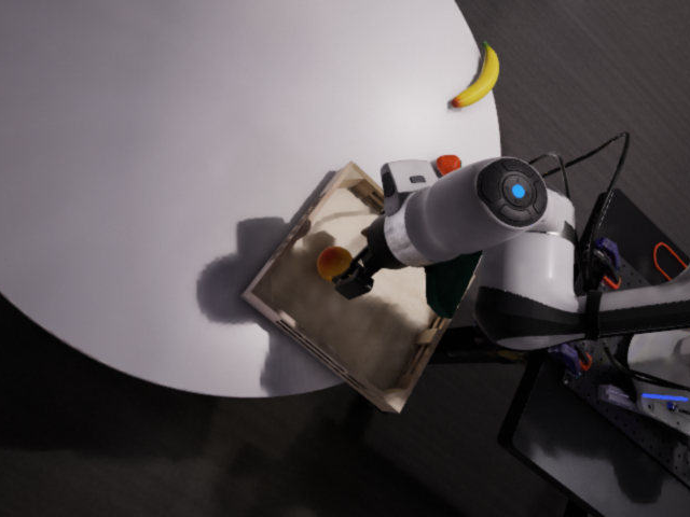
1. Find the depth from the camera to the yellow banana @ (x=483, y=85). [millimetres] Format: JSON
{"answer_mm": 1072}
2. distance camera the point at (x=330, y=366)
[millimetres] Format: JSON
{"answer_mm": 841}
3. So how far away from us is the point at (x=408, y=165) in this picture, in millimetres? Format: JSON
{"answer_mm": 642}
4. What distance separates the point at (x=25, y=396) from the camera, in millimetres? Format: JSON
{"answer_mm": 1289}
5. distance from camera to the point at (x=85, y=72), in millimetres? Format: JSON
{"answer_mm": 772}
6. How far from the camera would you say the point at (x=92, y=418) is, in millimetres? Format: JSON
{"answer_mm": 1343}
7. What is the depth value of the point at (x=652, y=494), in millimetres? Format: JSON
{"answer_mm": 1006}
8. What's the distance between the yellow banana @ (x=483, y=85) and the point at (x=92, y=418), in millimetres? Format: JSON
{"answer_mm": 1209}
